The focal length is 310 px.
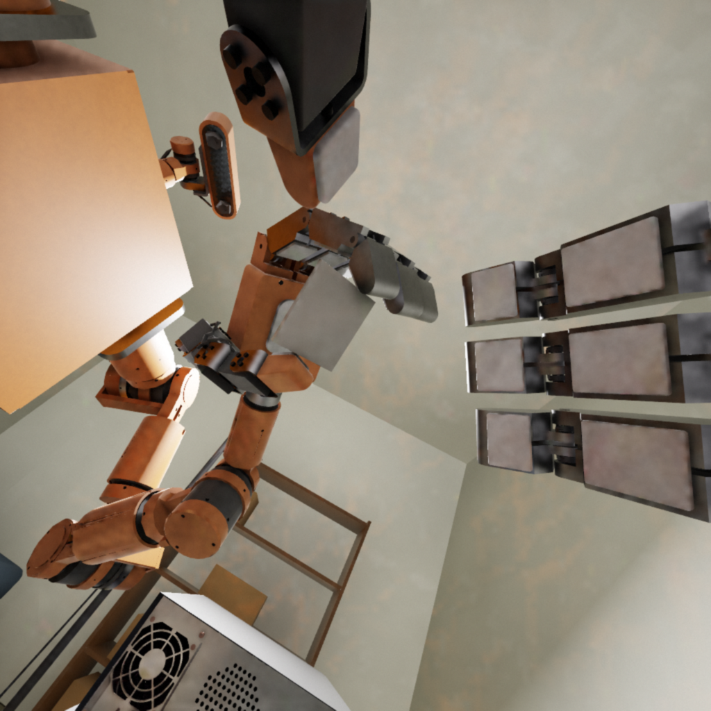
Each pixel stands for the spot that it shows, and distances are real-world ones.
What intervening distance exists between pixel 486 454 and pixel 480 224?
4.989 feet

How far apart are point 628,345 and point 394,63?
5.056 ft

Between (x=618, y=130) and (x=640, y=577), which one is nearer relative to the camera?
(x=640, y=577)

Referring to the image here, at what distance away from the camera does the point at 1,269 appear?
30.8 centimetres

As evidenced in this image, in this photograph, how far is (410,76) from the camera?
1.199m

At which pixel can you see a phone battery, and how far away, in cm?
[316, 339], 22.8 cm

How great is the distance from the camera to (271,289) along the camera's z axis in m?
0.308

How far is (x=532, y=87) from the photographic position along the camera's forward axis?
1.080m

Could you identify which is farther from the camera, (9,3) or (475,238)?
(475,238)

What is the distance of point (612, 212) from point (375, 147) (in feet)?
3.267

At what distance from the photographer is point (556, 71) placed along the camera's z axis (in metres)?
1.033

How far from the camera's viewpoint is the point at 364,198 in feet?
5.236

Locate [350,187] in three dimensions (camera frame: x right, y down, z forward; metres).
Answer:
(-0.023, -0.847, 1.584)

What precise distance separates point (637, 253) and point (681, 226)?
0.044 ft

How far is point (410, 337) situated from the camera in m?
2.089

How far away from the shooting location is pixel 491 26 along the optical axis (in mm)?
1029

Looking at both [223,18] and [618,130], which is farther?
[223,18]

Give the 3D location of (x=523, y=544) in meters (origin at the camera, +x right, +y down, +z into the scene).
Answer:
(0.820, 0.918, 1.533)
